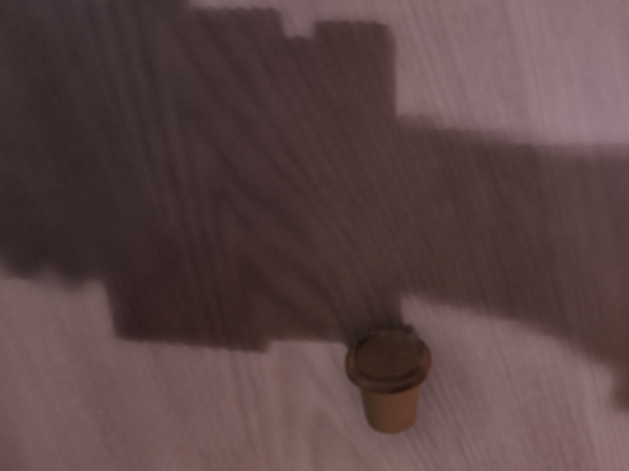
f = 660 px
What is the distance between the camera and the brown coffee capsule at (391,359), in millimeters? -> about 228 mm
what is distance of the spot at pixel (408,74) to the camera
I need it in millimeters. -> about 217 mm
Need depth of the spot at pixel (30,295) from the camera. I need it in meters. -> about 0.267 m
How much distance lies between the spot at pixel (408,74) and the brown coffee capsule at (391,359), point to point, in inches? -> about 3.8 in
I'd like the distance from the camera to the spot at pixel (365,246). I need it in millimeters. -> about 237 mm
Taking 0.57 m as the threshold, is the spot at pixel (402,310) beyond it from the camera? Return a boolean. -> false
